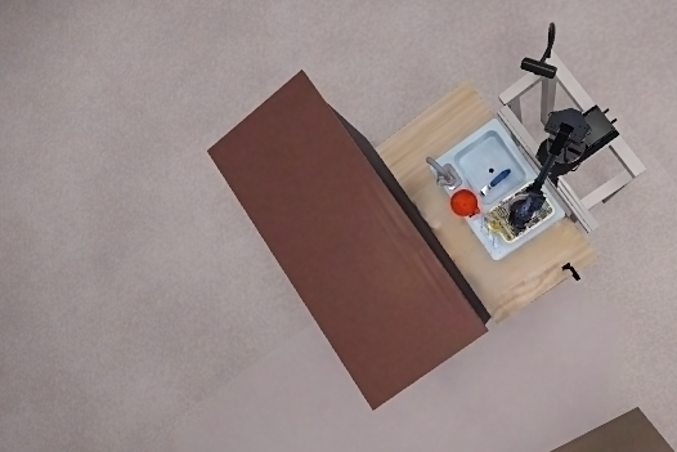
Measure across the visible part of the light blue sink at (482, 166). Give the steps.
Real size ≈ 27.0 cm
Opposite edges: (446, 191), (516, 144)
Size in the image = √((516 − 446)² + (191 − 144)²) = 84 px
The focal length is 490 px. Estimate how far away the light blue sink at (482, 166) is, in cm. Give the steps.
Depth = focal length × real size ÷ size in the image = 490 × 27.0 ÷ 84 = 157.5 cm
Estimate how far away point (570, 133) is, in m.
1.24
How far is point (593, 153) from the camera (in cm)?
157.9
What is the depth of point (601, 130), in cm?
152.7
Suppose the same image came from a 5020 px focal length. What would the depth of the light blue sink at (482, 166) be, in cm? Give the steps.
Depth = focal length × real size ÷ size in the image = 5020 × 27.0 ÷ 84 = 1613.6 cm
